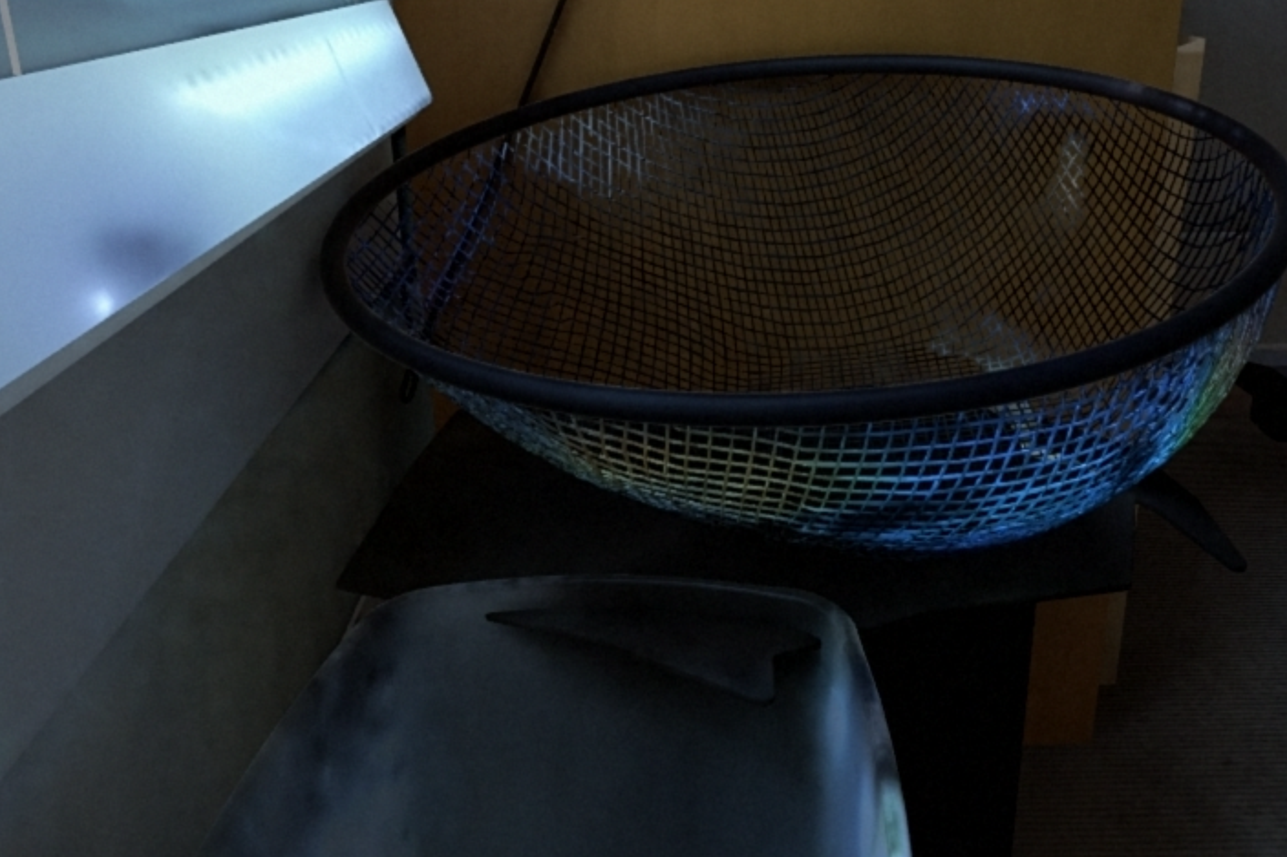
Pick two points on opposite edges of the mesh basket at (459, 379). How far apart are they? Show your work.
True size ≈ 34.8 cm
Opposite edges: (320, 284), (1264, 322)
Size in the image = √((1264 − 320)² + (322 − 284)²) = 945 px
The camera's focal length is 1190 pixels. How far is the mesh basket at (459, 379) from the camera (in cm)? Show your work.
Depth = focal length × true size / size in the image = 1190 × 34.8 / 945 = 43.8 cm
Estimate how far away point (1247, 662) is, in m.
0.939
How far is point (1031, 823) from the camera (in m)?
0.773
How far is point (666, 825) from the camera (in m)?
0.506
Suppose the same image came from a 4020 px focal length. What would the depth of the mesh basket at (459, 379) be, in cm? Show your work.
Depth = focal length × true size / size in the image = 4020 × 34.8 / 945 = 148.0 cm
